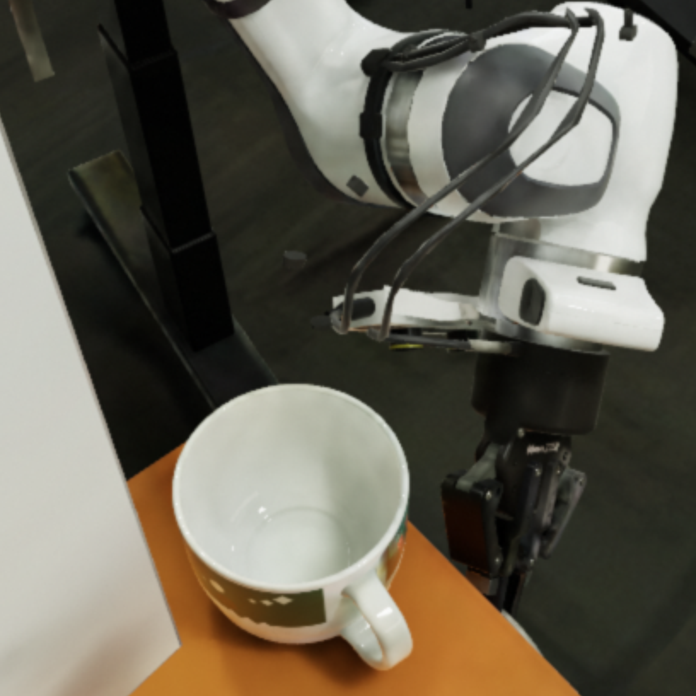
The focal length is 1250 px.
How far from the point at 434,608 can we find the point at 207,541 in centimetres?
12.9

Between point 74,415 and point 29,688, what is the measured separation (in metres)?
0.130

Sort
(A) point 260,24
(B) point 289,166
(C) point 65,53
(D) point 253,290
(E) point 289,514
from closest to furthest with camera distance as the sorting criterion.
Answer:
1. (A) point 260,24
2. (E) point 289,514
3. (D) point 253,290
4. (B) point 289,166
5. (C) point 65,53

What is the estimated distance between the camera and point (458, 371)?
1477 mm

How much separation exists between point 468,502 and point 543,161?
0.617ft

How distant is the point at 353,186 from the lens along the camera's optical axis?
1.829 ft

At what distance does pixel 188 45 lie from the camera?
183.6 cm

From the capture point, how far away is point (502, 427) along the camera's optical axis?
0.695 metres

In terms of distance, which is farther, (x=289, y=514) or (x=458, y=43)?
(x=289, y=514)

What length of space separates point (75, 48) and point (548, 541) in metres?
1.331

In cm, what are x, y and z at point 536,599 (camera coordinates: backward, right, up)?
(-130.3, 19.6, -26.1)

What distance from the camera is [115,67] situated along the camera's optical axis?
1.114 m

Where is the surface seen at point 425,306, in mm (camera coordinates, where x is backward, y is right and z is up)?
(-715, 44, 24)

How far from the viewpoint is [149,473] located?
29.04 inches

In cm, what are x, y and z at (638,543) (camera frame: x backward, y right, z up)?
(-133.8, 31.0, -20.8)

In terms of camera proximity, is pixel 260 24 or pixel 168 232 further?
pixel 168 232

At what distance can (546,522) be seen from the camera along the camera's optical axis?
733 mm

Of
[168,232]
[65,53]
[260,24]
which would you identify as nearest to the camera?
[260,24]

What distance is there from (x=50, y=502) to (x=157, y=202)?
0.864 meters

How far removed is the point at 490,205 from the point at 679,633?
0.794 m

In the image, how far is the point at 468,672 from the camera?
2.165 ft

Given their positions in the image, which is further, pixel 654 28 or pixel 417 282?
pixel 417 282

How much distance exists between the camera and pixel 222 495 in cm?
69.6
